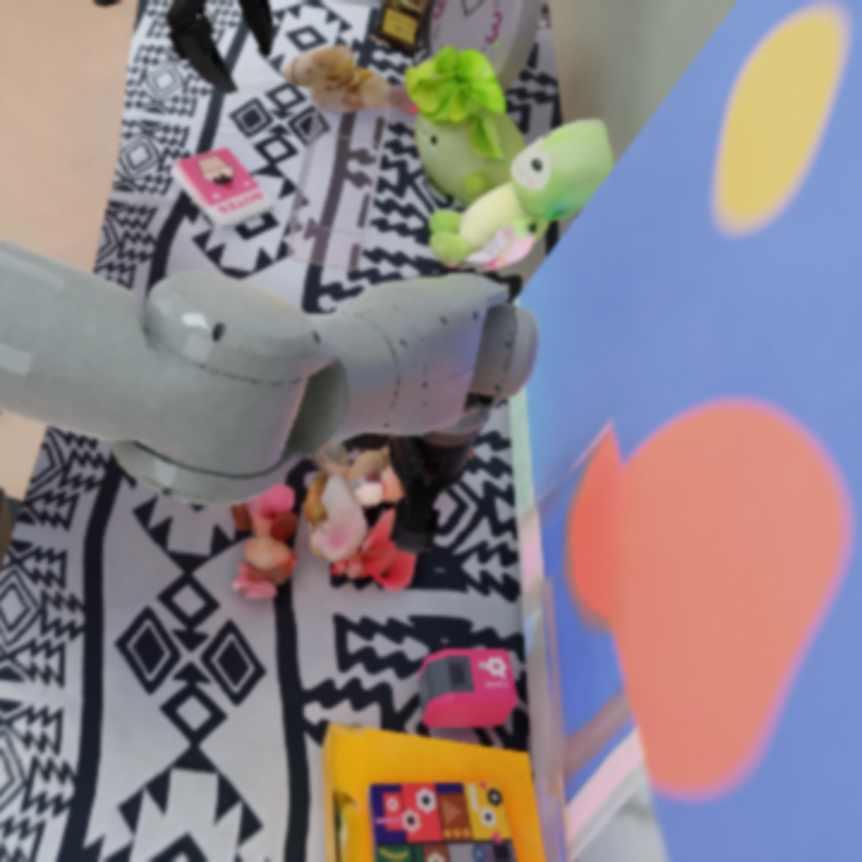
Measured from the camera, the green plush toy near (513, 226) is 136 cm away.
The breadth of the pink pencil sharpener is about 9 cm.
The photo places the pink pencil sharpener at a depth of 104 cm.
